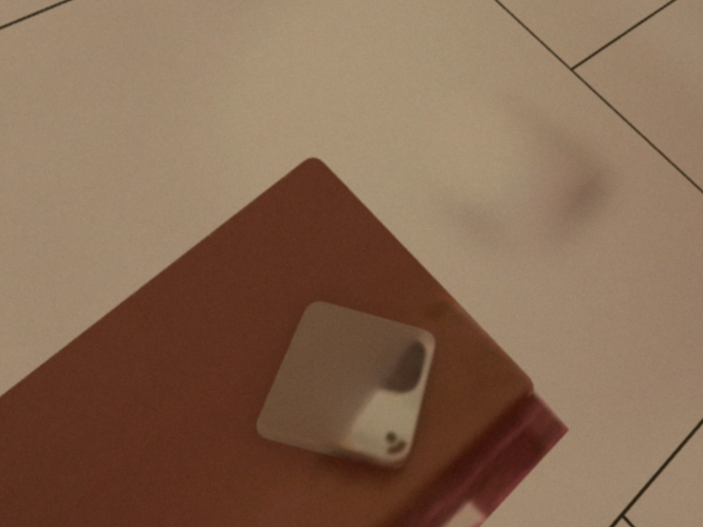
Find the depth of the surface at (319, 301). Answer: about 0.48m
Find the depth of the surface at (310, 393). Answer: about 0.44m
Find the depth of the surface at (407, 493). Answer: about 0.43m
